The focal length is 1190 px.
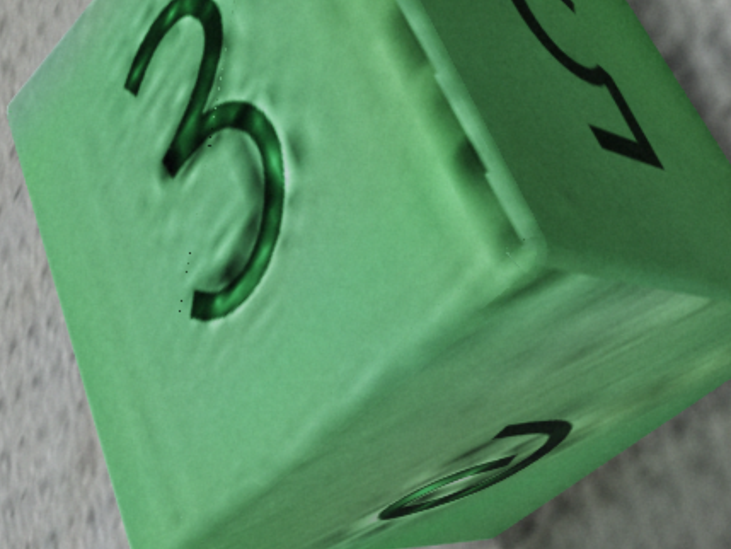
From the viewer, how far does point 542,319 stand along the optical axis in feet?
0.390

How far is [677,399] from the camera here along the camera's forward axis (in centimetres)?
16.2

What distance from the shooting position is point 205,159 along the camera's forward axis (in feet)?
0.460

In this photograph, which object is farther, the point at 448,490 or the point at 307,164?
the point at 448,490

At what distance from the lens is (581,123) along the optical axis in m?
0.134

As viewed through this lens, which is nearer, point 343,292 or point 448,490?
point 343,292

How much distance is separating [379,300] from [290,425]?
0.057ft

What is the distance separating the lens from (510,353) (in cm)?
12.3

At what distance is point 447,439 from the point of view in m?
0.139

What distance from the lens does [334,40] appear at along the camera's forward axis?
127 mm

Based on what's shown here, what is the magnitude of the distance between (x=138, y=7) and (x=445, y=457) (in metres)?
0.068

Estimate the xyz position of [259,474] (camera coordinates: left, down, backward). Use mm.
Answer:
(11, 21, -129)

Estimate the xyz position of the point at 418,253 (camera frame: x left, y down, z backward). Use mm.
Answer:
(-5, -2, -116)

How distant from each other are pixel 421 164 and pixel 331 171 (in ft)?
0.041

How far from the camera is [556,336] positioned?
12.4cm

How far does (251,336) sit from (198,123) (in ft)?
0.090

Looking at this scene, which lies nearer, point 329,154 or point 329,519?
point 329,154

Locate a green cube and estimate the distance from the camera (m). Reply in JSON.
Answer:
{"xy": [397, 145], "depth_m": 0.120}
